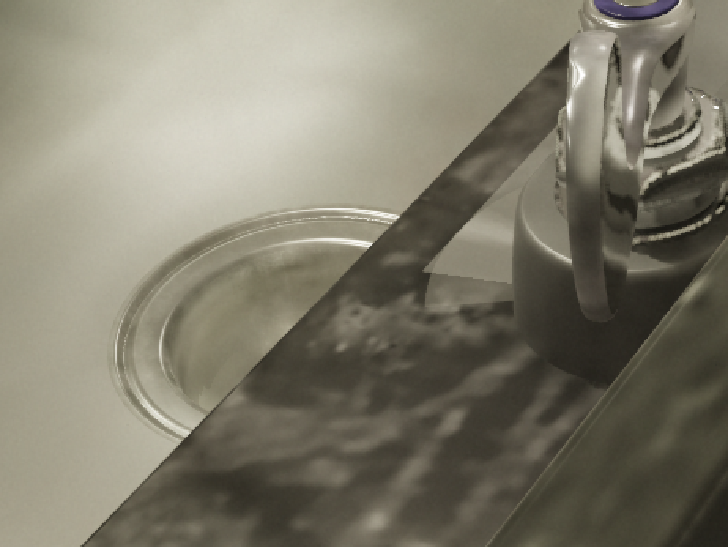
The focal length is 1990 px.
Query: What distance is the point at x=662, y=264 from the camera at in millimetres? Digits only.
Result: 346
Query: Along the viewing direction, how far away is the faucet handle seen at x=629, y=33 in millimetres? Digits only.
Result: 331
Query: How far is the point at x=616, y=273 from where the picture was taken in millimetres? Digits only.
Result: 275
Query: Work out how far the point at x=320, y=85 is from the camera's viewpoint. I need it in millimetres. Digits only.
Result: 719
